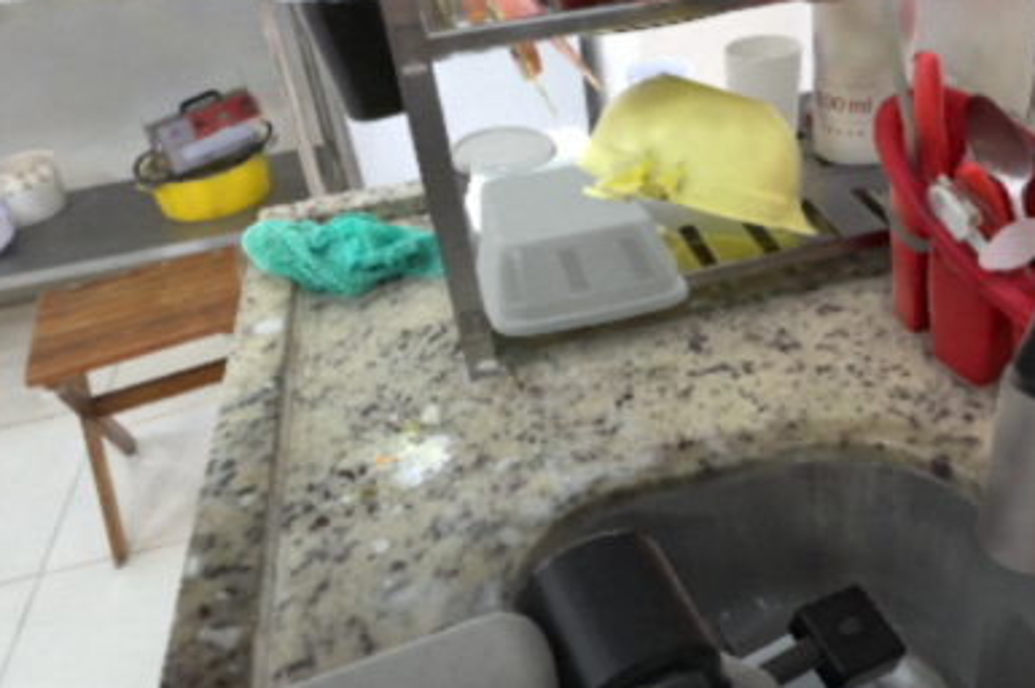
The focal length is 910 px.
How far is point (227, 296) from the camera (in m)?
1.71
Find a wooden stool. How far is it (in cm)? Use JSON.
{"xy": [192, 296], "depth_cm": 171.9}
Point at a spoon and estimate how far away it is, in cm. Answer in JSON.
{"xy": [1020, 248], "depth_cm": 46.6}
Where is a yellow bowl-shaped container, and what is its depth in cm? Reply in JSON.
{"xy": [649, 130], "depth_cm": 61.8}
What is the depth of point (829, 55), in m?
0.74
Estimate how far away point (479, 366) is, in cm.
61.0
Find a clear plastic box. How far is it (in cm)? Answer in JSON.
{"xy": [573, 243], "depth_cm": 55.0}
